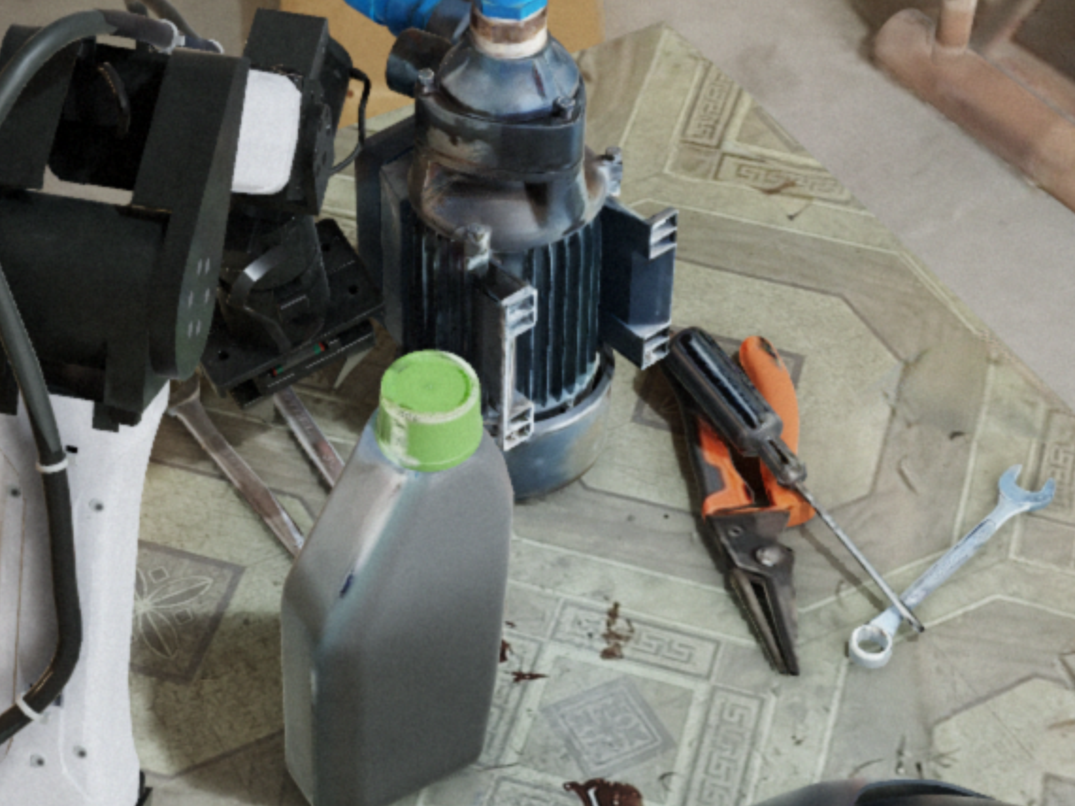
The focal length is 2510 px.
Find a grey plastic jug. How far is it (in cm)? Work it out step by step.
Pixel: (351, 595)
Opposite edges: (279, 604), (501, 628)
Size in the image = sqrt((501 - 279)^2 + (628 - 604)^2) = 223 px
Physical size: about 10.6 cm
Depth = focal length * physical size / size in the image = 2510 * 10.6 / 223 = 119.3 cm
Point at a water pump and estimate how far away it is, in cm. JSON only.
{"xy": [498, 172], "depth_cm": 122.4}
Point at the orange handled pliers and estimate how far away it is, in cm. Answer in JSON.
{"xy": [759, 559], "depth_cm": 130.8}
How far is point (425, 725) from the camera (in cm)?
117.7
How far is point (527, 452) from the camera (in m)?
1.323
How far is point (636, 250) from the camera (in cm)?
127.9
